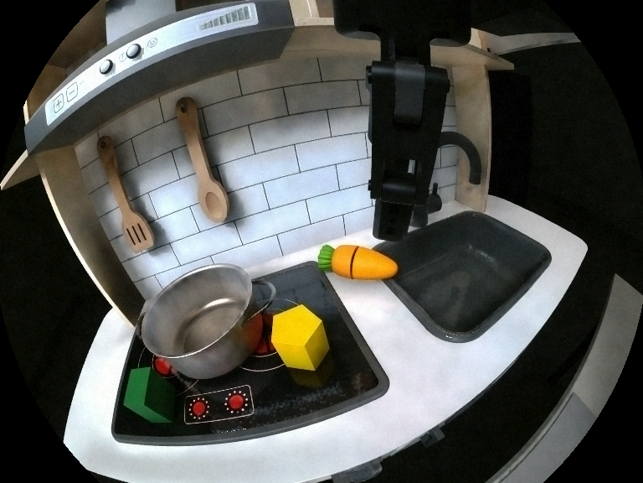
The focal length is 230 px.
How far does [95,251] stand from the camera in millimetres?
186

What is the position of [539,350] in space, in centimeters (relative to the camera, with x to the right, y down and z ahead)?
(81.5, 40.5, 48.7)

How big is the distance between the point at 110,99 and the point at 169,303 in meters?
0.22

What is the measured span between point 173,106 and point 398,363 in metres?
0.35

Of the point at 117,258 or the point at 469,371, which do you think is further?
the point at 117,258

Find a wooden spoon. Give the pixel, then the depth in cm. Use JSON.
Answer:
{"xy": [187, 120], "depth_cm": 18.6}

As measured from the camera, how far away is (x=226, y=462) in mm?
96

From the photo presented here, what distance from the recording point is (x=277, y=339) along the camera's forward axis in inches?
5.85

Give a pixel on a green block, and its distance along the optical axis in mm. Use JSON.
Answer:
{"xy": [152, 388], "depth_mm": 119}

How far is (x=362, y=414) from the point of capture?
0.410 feet

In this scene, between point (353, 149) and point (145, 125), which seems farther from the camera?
point (353, 149)

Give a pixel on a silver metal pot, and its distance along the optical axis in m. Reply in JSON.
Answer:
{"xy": [208, 318], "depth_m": 0.228}

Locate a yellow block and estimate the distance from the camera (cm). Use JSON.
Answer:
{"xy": [295, 343], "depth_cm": 14.3}

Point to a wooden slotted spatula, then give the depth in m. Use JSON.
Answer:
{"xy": [137, 230], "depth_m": 0.214}

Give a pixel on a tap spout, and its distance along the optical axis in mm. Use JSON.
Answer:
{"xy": [463, 142], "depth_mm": 261}

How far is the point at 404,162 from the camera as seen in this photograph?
16.8 centimetres

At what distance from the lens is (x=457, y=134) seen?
25.8 cm

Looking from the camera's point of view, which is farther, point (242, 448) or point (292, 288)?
point (292, 288)

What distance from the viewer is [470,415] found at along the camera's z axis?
424 mm

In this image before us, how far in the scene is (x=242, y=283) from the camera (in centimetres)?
22.3

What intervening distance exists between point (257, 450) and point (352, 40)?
36.4 cm

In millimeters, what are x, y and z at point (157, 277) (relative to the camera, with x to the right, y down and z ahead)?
(-242, 53, 270)

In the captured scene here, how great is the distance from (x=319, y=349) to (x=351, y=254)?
107 mm
